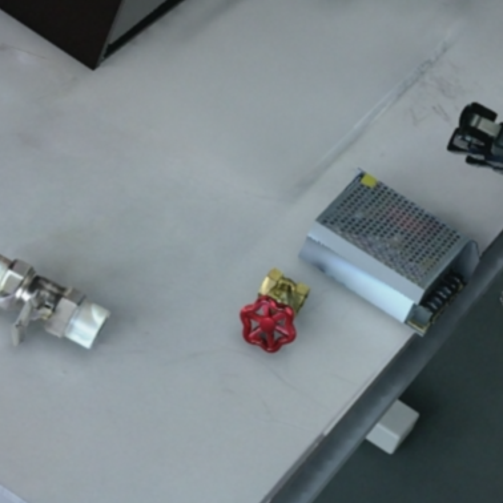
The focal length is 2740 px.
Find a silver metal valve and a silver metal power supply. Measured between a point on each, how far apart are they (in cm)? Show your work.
Silver metal valve: pixel (68, 302), depth ≈ 202.8 cm
Silver metal power supply: pixel (434, 254), depth ≈ 222.9 cm
Offset in the image plane ≈ 27.6 cm
Depth offset = 222.9 - 202.8 = 20.1 cm
Distance = sqrt(offset in the image plane^2 + depth offset^2) = sqrt(27.6^2 + 20.1^2) = 34.1 cm
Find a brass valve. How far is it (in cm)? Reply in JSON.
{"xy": [292, 298], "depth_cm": 215.4}
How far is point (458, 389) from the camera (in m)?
3.374
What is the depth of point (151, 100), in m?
2.309
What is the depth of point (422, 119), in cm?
243.8
